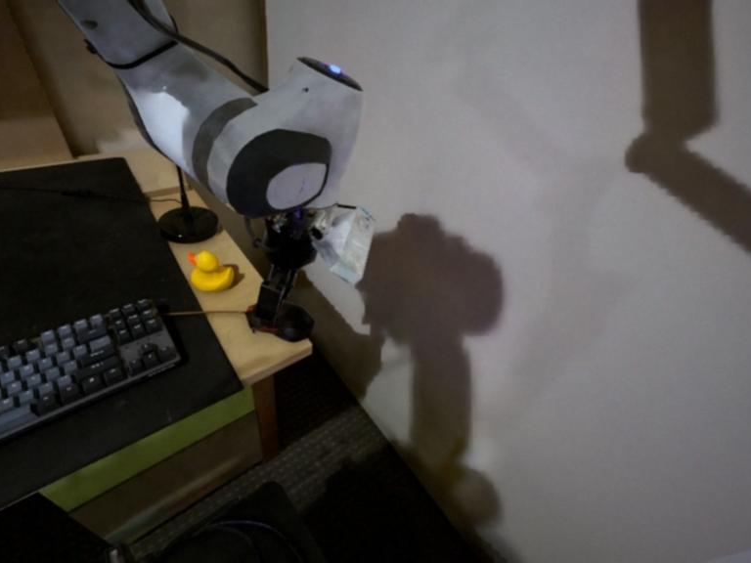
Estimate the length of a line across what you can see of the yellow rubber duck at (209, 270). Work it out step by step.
Physical size: about 7.3 cm
Endpoints: (191, 273), (232, 268)
Size in the image = sqrt((232 - 191)^2 + (273 - 268)^2) = 41 px
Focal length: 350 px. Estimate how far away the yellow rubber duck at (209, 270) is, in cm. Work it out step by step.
Distance = focal length * physical size / size in the image = 350 * 7.3 / 41 = 62.3 cm
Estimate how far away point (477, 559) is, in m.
1.013
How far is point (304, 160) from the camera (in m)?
0.300
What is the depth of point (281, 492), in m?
0.440
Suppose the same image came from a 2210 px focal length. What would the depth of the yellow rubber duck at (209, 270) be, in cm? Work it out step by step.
Distance = focal length * physical size / size in the image = 2210 * 7.3 / 41 = 393.5 cm
